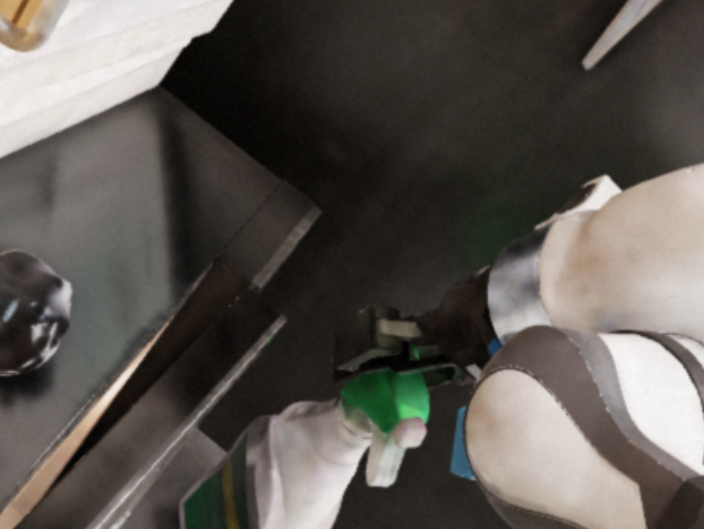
Pixel (335, 22) is how far from the camera? I need it in cm. Leave out the unit.
Answer: 107
Is pixel (671, 515) out past 140 cm from the camera? True or false?
Answer: False
Say the depth of pixel (528, 299). I need it in cm. Leave out the unit.
Answer: 90
